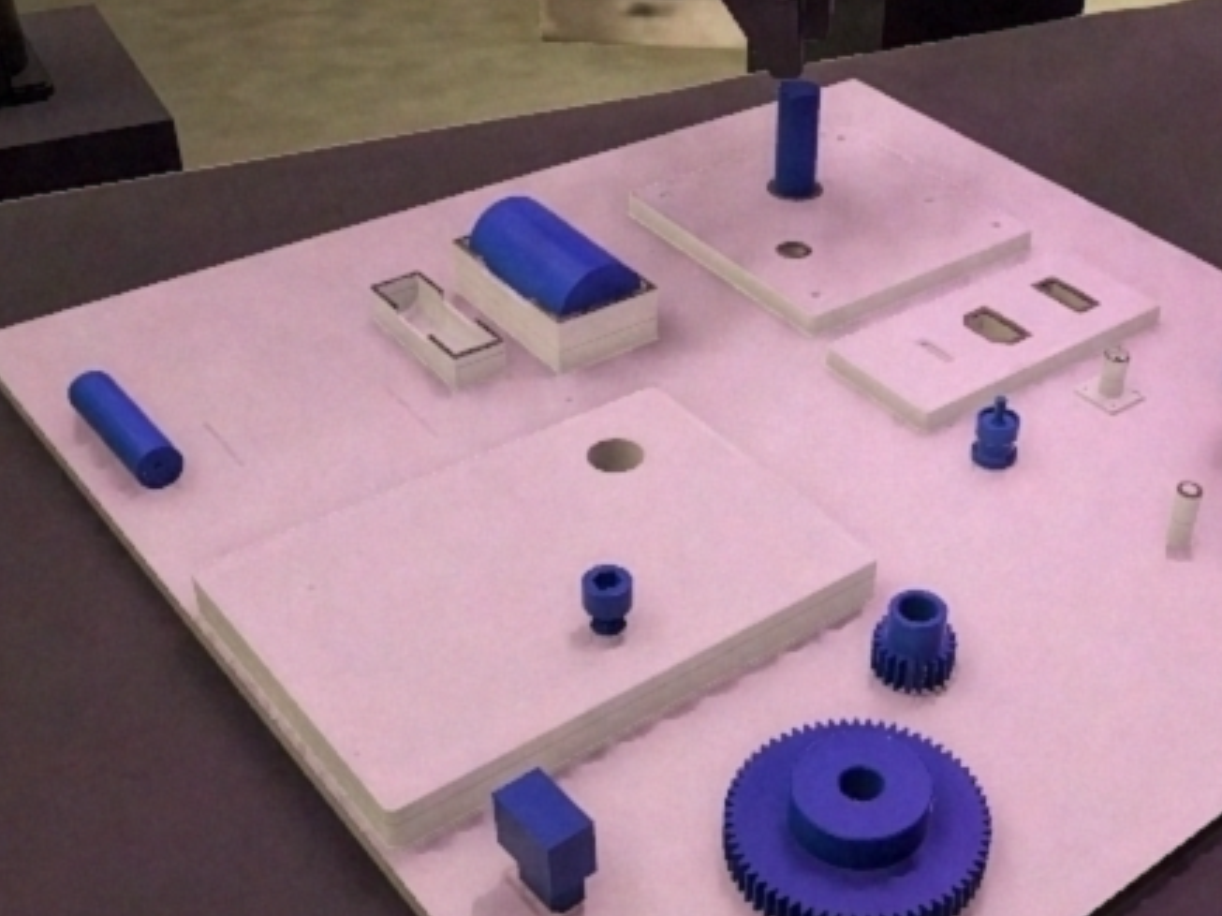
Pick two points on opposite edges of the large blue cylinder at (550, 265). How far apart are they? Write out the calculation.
Physical size: about 2.9 cm
Edge pixels: (526, 300), (576, 230)
Apparent size = sqrt((576 - 526)^2 + (300 - 230)^2) = 86 px
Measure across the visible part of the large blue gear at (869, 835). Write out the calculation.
Physical size: about 6.1 cm
Edge pixels: (722, 821), (988, 847)
Apparent size = sqrt((988 - 722)^2 + (847 - 821)^2) = 267 px
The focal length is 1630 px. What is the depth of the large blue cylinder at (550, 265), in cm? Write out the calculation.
Distance from the camera = focal length * physical size / apparent size = 1630 * 2.9 / 86 = 55.0 cm
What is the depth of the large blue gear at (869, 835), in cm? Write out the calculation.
Distance from the camera = focal length * physical size / apparent size = 1630 * 6.1 / 267 = 37.2 cm
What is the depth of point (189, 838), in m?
0.380
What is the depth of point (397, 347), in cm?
53.9
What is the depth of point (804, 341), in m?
0.559
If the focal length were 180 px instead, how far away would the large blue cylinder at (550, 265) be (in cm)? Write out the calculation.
Distance from the camera = focal length * physical size / apparent size = 180 * 2.9 / 86 = 6.1 cm
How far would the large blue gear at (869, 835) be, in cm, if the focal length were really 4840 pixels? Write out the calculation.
Distance from the camera = focal length * physical size / apparent size = 4840 * 6.1 / 267 = 110.6 cm
